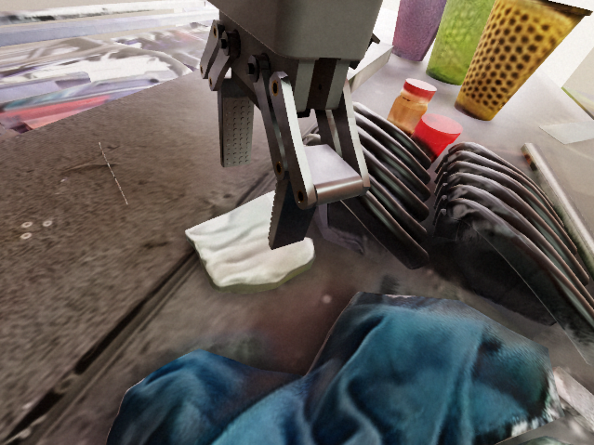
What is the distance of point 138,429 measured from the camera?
5.21 inches

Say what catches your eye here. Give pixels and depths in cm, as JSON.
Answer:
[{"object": "yellow container", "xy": [527, 44], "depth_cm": 48.9}]

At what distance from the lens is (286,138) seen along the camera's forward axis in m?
0.112

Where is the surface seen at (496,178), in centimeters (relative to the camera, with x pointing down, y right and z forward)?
(-4.1, 18.6, 26.1)

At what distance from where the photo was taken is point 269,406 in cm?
14.7

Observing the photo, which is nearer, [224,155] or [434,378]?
[434,378]

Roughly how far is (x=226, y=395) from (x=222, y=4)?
0.190 m

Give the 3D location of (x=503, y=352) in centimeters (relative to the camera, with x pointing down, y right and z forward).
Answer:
(8.2, 13.1, 17.8)

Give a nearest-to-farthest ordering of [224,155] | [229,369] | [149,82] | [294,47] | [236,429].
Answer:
[294,47] → [236,429] → [229,369] → [224,155] → [149,82]

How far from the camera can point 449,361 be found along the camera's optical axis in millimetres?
152

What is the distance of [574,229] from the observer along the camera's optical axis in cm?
34.9

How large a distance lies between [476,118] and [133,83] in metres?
1.304

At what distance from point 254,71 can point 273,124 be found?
24 millimetres

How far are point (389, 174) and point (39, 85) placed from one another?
111.9 cm

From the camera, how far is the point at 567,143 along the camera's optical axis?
23.32 inches

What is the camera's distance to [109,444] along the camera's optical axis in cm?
13.3

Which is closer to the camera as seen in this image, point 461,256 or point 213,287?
point 213,287

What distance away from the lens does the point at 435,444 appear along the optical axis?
132 mm
